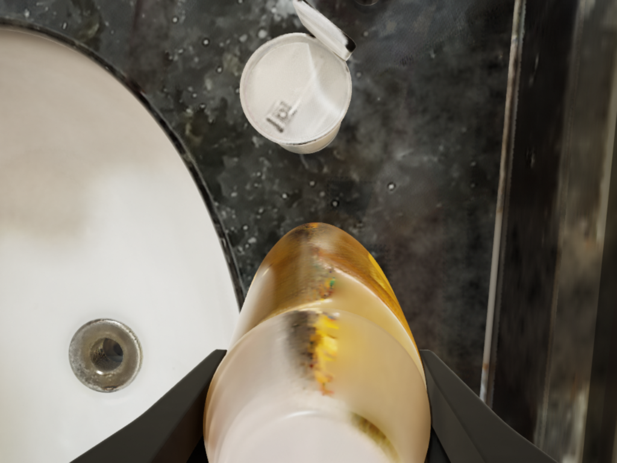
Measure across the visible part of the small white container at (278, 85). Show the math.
True size ≈ 3.5 cm
Edge pixels: (258, 48), (345, 114)
Size in the image = √((345 - 258)² + (114 - 48)²) = 109 px
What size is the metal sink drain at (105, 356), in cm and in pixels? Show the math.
True size ≈ 6.0 cm
Edge pixels: (88, 321), (122, 389)
Size in the image = √((122 - 88)² + (389 - 321)²) = 76 px
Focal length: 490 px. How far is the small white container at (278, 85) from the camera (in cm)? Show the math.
Distance from the camera = focal length × true size / size in the image = 490 × 3.5 / 109 = 15.7 cm
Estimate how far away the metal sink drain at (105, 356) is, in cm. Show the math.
Distance from the camera = focal length × true size / size in the image = 490 × 6.0 / 76 = 38.7 cm
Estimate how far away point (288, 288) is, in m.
0.105
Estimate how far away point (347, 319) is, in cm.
9.0
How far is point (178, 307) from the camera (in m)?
0.372
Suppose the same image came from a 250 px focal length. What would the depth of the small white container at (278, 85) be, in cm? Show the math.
Distance from the camera = focal length × true size / size in the image = 250 × 3.5 / 109 = 8.0 cm
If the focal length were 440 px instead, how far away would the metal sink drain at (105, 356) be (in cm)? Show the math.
Distance from the camera = focal length × true size / size in the image = 440 × 6.0 / 76 = 34.7 cm
